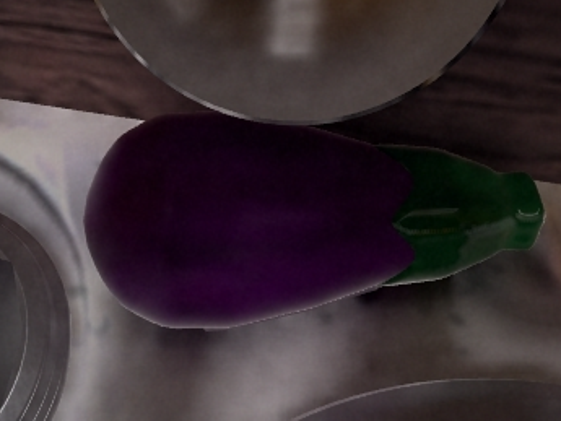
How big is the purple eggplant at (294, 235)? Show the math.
Actual size ≈ 5.8 cm
Endpoints: (86, 201), (471, 265)
Size in pixels = sqrt((471 - 86)^2 + (265 - 201)^2) = 390 px
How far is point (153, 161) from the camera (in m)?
0.101
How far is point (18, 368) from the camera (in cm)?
11.1
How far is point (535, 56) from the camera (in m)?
0.108
